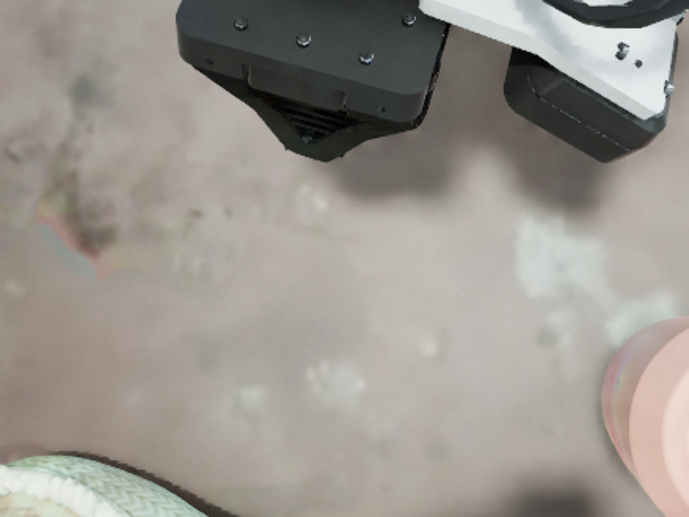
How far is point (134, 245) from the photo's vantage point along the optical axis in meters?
0.58

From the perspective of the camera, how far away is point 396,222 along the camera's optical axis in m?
0.56

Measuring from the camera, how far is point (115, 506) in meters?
0.50

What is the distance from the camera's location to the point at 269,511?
56.0 centimetres

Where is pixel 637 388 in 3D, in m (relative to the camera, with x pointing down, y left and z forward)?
(0.043, -0.098, 0.392)

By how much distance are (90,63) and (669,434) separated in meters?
0.35

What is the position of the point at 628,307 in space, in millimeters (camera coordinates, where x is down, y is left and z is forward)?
(22, -131, 542)

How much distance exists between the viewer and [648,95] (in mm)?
297

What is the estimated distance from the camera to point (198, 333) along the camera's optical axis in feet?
1.87

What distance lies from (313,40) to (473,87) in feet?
0.91

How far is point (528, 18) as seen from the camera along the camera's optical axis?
11.25 inches

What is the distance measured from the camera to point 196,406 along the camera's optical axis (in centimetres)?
56.8

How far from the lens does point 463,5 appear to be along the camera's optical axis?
0.29 metres

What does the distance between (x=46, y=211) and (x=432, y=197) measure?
0.628ft

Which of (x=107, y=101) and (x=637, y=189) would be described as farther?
(x=107, y=101)

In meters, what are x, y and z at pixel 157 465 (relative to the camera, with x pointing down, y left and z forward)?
(0.099, 0.089, 0.569)

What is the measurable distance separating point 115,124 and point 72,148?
0.96 inches

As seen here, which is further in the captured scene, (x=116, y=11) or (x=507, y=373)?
(x=116, y=11)

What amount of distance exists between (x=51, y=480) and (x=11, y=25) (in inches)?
9.06

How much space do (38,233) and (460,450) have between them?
0.759 feet
